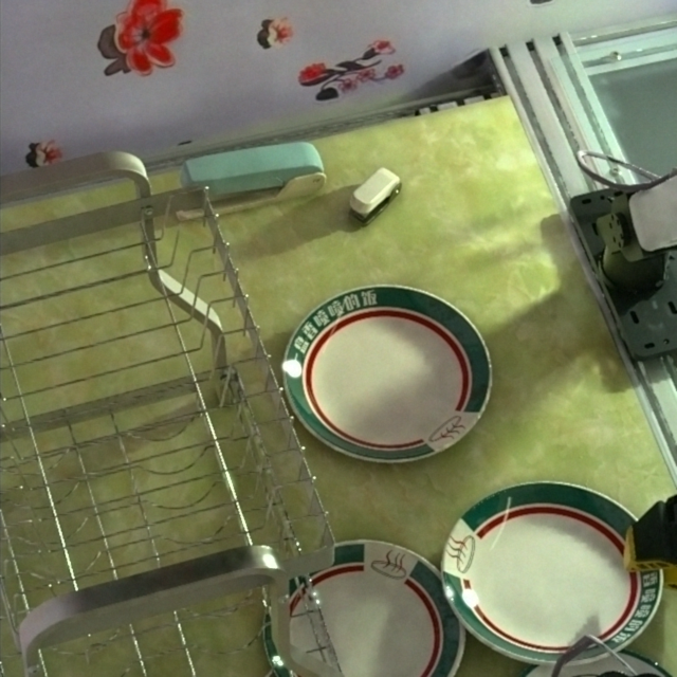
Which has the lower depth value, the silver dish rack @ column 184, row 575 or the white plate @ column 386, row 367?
The silver dish rack is nearer.
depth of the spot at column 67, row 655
2.16m, roughly.
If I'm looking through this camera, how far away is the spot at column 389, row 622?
Around 2.18m.
